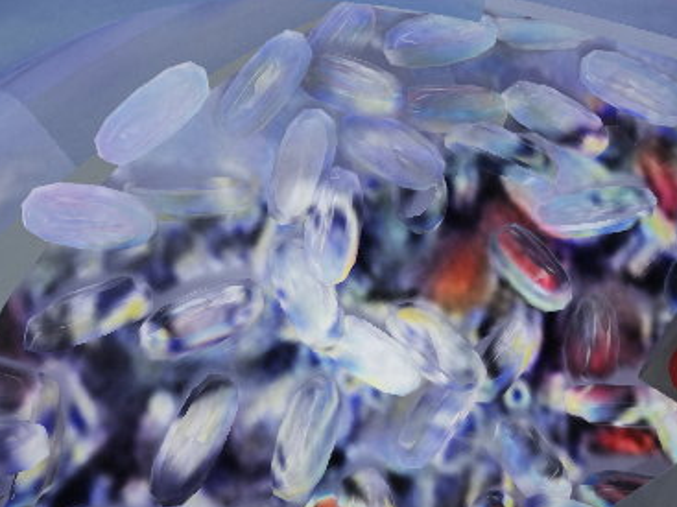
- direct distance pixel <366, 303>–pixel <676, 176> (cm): 7.3
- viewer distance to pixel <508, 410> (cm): 22.4
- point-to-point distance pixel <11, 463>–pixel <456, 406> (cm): 8.6
